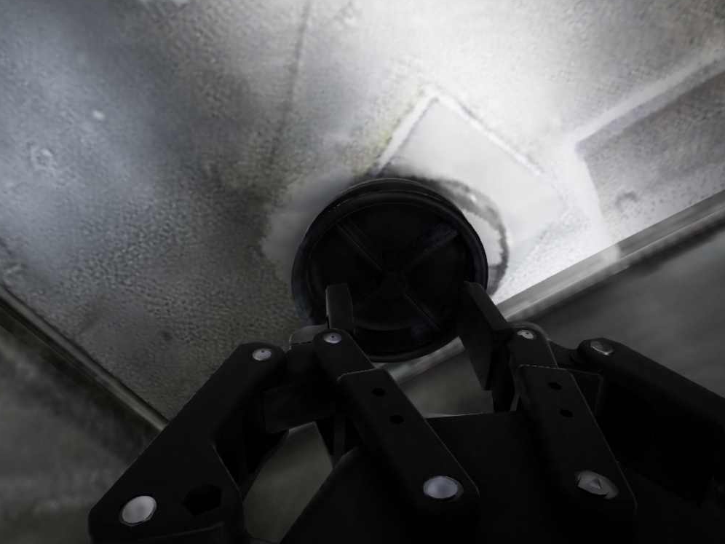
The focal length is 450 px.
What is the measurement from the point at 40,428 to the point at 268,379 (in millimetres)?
156

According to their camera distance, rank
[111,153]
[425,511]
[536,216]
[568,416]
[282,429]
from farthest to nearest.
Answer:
[536,216]
[111,153]
[282,429]
[568,416]
[425,511]

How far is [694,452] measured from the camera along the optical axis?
0.11 meters

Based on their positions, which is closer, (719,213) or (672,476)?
(672,476)

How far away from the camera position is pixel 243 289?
0.22 meters

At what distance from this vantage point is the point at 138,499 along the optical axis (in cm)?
7.4

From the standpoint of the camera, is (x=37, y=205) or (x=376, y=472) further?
(x=37, y=205)

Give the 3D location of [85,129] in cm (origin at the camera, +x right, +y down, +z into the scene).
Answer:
(-11.0, -5.6, 17.9)

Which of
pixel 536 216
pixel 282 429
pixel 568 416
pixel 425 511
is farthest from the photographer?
pixel 536 216

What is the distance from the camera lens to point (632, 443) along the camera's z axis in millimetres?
122

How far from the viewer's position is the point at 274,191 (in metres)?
0.20

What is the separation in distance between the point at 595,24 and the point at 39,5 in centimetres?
20.6

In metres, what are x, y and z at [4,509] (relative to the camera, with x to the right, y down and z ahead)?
(-0.137, 0.091, 0.173)

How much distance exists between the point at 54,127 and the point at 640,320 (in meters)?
0.26

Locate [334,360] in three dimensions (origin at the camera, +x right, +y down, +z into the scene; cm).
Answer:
(-0.7, 2.2, 11.1)

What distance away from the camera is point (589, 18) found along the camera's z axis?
177 mm

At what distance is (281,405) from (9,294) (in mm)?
169

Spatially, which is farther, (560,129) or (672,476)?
(560,129)

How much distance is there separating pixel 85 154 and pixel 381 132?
12.1cm

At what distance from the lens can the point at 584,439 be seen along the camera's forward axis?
0.276ft

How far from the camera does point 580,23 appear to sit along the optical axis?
0.583 feet

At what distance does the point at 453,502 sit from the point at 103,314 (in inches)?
8.03

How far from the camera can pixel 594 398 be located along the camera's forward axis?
0.395ft
